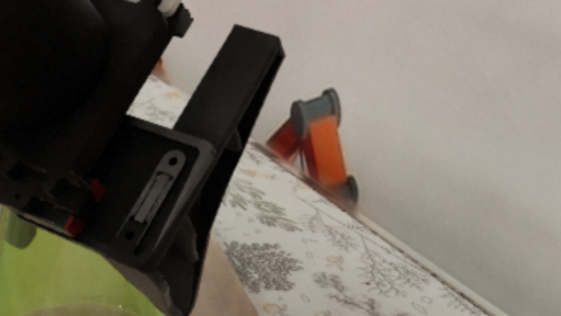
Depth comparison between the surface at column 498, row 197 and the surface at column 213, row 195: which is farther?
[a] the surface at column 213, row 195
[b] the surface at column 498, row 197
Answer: [b] the surface at column 498, row 197
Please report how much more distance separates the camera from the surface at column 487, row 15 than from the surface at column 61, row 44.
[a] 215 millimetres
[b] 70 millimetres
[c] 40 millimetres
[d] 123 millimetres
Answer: [a] 215 millimetres
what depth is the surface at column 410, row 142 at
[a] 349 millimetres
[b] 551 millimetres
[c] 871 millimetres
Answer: [b] 551 millimetres
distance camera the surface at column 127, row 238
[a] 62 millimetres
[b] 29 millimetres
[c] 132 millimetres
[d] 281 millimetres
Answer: [d] 281 millimetres
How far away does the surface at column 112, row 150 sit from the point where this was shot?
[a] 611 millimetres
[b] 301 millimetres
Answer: [b] 301 millimetres
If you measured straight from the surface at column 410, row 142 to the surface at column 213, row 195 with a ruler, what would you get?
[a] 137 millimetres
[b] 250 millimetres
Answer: [b] 250 millimetres
